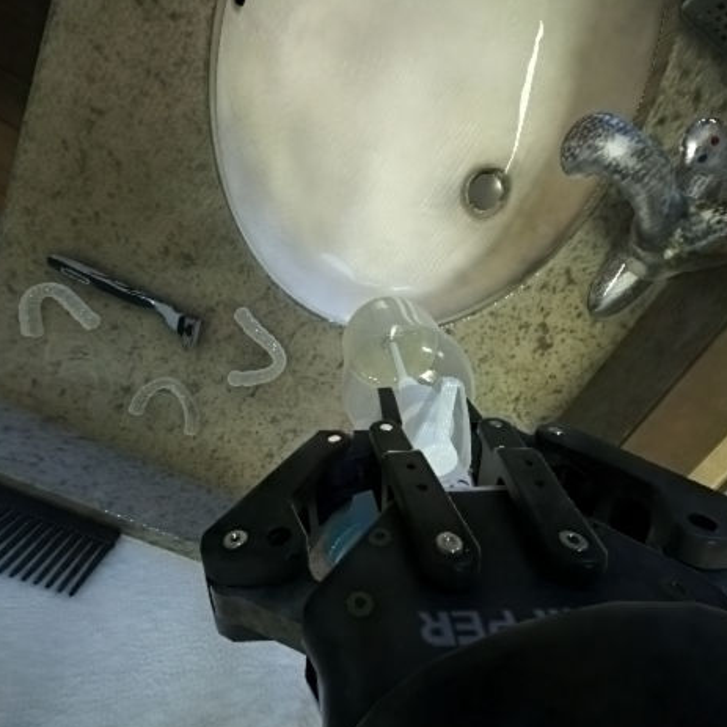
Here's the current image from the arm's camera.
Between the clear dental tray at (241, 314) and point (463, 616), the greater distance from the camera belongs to the clear dental tray at (241, 314).
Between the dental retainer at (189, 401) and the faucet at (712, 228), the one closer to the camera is the faucet.
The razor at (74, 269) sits 30 cm from the camera.
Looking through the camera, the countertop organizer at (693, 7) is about 28 cm away.
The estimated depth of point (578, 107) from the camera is 40 cm.
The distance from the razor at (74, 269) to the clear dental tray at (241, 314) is 14 cm.
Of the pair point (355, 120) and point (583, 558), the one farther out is point (355, 120).
